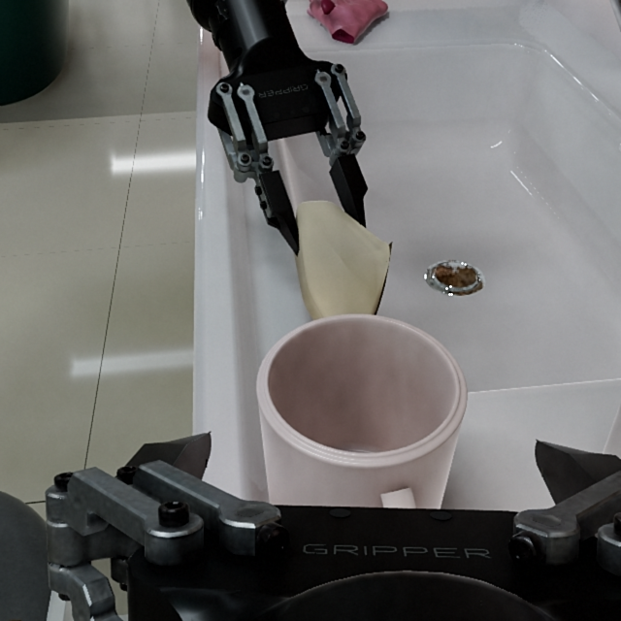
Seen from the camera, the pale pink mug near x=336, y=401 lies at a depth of 0.33 m.
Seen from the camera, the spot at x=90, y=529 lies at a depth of 0.14 m.
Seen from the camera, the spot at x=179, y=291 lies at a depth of 1.72 m.
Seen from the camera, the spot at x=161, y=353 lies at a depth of 1.55 m.
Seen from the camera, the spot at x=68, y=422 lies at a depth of 1.39 m.
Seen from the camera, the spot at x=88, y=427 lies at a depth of 1.38 m.
